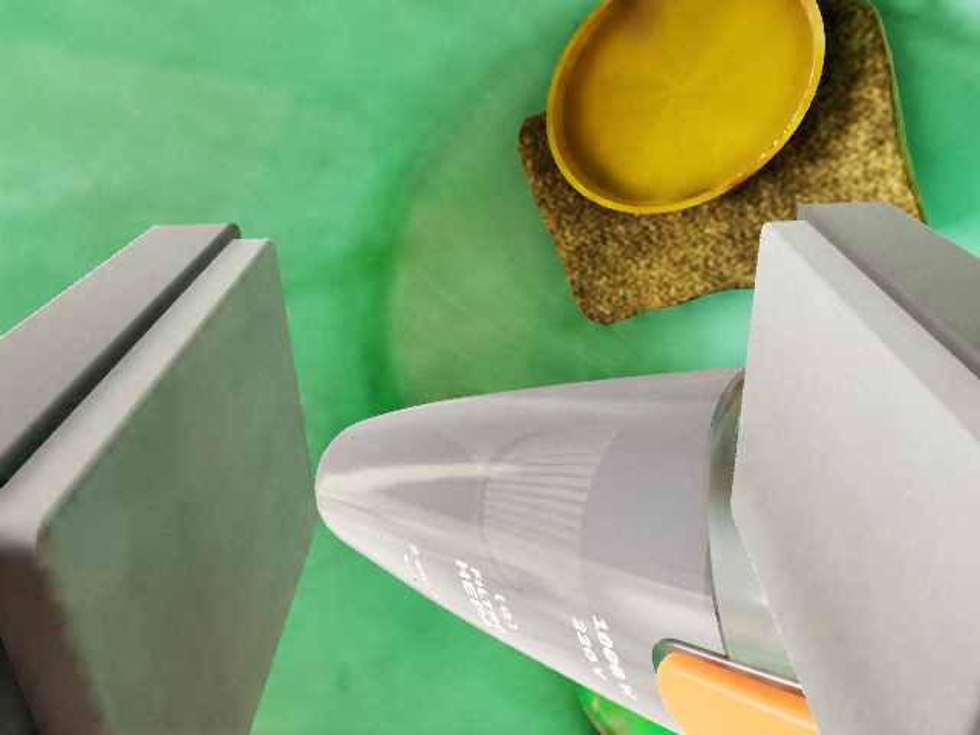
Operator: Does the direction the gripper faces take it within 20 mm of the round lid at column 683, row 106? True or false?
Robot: False.
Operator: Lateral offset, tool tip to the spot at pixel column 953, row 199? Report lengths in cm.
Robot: Right: 13.2 cm.
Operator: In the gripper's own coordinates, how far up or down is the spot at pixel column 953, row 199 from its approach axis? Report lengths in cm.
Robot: Down: 3.5 cm.
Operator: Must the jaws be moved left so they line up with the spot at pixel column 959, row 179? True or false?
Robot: False.
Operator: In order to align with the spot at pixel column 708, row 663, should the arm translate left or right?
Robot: Right.
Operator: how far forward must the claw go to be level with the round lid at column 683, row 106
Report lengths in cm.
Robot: 18.3 cm.
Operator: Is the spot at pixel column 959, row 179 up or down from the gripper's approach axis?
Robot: Down.
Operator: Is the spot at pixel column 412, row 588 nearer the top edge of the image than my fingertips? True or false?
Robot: False.
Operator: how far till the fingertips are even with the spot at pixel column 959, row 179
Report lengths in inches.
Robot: 7.3 in.
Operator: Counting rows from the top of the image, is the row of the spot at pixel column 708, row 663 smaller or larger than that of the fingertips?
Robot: Larger.
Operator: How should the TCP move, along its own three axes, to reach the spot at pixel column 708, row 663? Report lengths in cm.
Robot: Right: 3.8 cm, down: 9.0 cm, forward: 5.6 cm.
